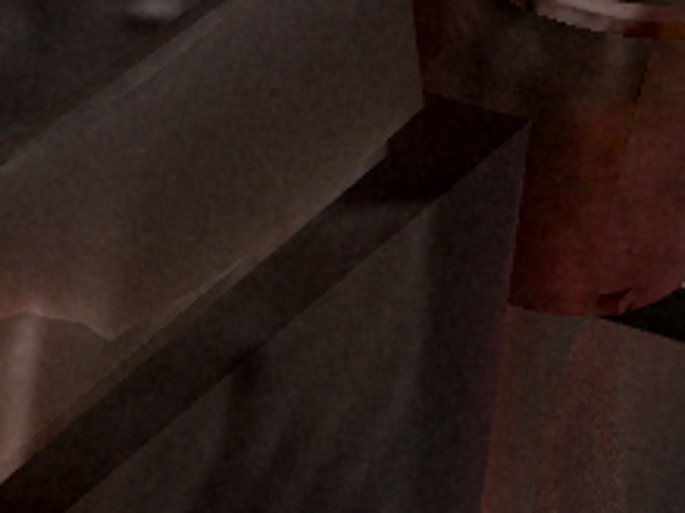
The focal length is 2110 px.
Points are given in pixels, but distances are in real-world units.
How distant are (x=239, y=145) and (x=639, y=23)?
12.7 cm

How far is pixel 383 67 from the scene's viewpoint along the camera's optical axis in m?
0.477

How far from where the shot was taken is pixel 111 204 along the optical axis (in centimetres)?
42.9

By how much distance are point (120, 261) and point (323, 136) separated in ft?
0.191

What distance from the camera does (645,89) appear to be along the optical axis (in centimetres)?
54.6

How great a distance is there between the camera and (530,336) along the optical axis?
790 millimetres

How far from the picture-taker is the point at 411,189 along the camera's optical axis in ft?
1.680

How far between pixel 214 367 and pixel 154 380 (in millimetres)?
13

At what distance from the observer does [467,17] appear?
1.801 feet

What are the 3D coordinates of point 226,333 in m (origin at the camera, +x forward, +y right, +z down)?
(0.479, -0.026, 0.017)

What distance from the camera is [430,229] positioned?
0.511 metres

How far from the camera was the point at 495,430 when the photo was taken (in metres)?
0.793

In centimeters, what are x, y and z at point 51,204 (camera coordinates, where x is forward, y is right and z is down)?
(41.6, -5.6, -1.0)

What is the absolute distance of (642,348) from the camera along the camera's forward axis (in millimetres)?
887

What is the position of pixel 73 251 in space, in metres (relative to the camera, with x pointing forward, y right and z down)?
(0.425, -0.053, -0.001)
